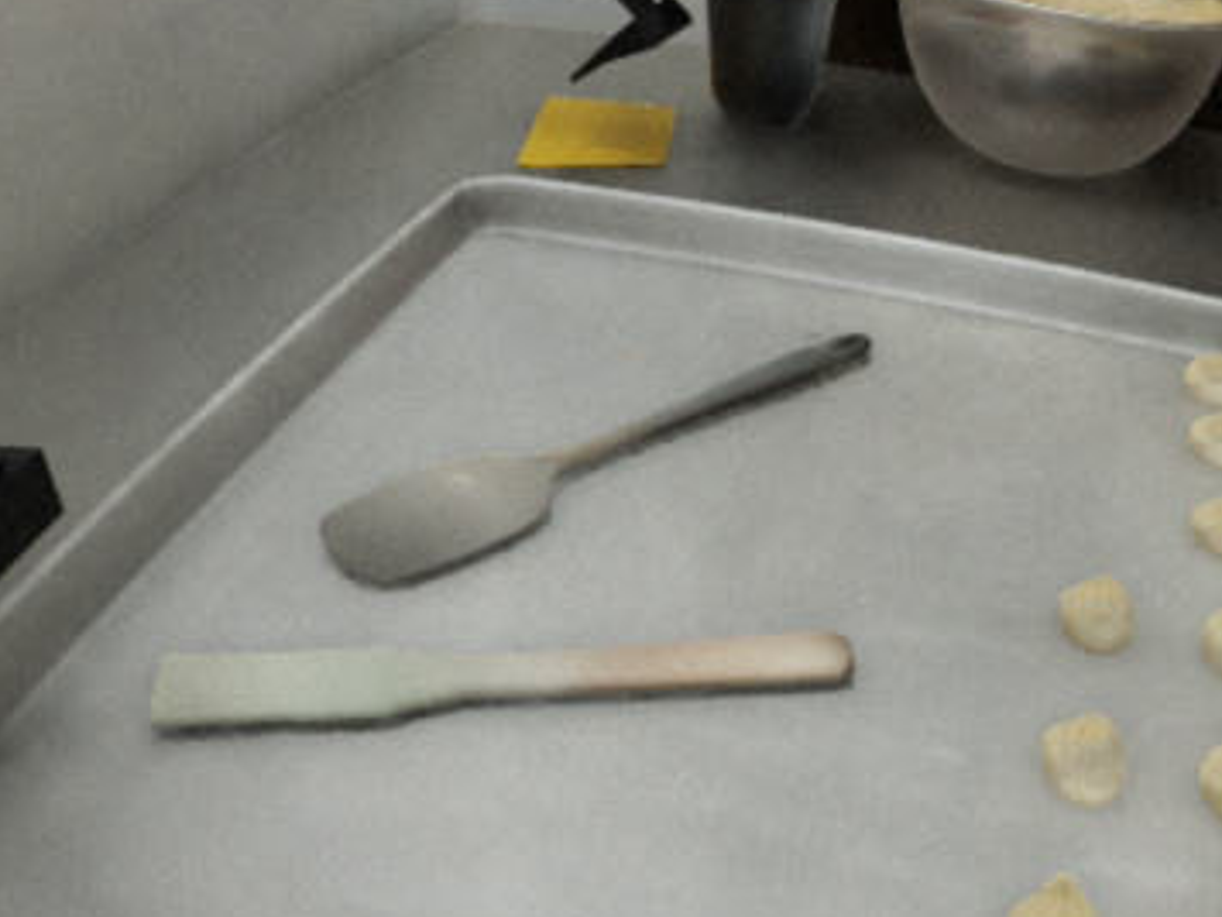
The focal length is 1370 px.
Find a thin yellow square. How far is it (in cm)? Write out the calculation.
Pixel: (623, 142)
Edge pixels: (532, 132), (671, 132)
Size in pixels = 671 − 532 = 139 px
True size ≈ 8.9 cm
Distance = focal length × true size ÷ size in pixels = 1370 × 8.9 ÷ 139 = 87.7 cm
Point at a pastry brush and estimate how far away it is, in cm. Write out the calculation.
Pixel: (406, 674)
Edge pixels: (151, 691), (854, 661)
Size in pixels = √((854 − 151)² + (691 − 661)²) = 704 px
True size ≈ 22.5 cm
Distance = focal length × true size ÷ size in pixels = 1370 × 22.5 ÷ 704 = 43.8 cm
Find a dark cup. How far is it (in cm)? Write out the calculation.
Pixel: (753, 56)
Edge pixels: (707, 22), (829, 22)
Size in pixels = 829 − 707 = 122 px
True size ≈ 7.9 cm
Distance = focal length × true size ÷ size in pixels = 1370 × 7.9 ÷ 122 = 88.7 cm
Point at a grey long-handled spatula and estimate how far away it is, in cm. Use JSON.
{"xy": [478, 492], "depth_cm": 50.3}
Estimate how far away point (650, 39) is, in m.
0.75
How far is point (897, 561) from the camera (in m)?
0.49
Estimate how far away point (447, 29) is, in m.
1.07
